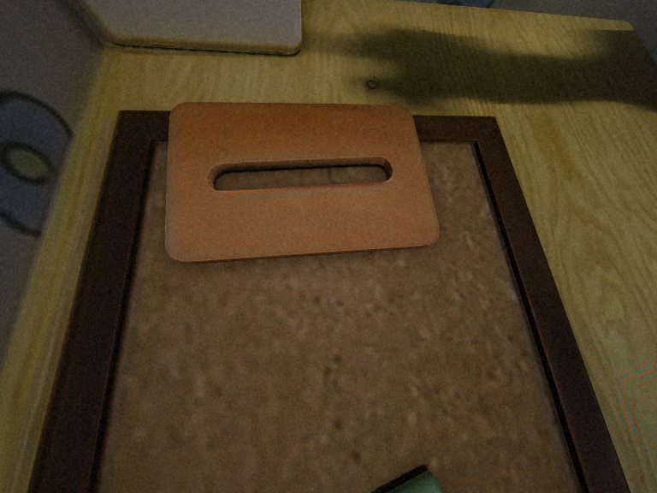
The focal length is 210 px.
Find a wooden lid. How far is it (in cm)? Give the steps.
Location: (251, 139)
Opposite edges: (167, 182), (428, 182)
Size in pixels = 428 - 167 = 261 px
Actual size ≈ 17.6 cm
Depth = focal length · actual size / size in pixels = 210 · 17.6 / 261 = 14.2 cm
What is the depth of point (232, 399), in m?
0.113
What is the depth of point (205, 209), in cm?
13.1
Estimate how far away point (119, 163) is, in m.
0.140
